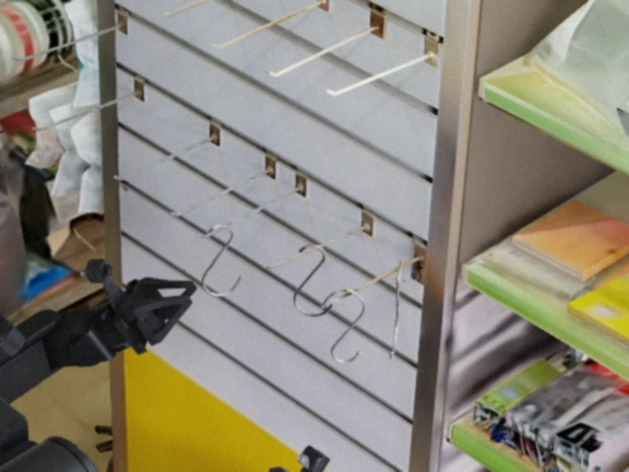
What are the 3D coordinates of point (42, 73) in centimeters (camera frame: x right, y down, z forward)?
(-56.1, -33.4, 400.6)

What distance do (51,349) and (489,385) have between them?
2.043 ft

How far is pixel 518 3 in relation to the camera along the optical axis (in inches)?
93.99

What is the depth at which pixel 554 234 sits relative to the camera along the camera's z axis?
257.2 cm

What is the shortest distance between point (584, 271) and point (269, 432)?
2.325 ft

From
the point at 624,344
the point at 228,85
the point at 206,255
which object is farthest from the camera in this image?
the point at 206,255

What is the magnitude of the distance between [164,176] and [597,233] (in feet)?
2.328

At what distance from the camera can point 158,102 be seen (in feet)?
9.444

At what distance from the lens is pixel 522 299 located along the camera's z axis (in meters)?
2.493

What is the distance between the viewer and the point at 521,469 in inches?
103.71

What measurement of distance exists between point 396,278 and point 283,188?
8.86 inches

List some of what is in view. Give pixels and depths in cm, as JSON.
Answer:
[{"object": "pale flat stationery", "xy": [499, 256], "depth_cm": 255.1}]

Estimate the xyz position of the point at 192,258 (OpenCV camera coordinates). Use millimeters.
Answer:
(-186, 34, 2977)

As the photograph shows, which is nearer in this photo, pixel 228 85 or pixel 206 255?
pixel 228 85

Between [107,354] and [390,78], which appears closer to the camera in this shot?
[390,78]

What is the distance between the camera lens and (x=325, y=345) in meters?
2.815

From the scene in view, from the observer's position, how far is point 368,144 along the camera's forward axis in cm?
256.7

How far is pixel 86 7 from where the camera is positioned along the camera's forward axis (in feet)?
9.555
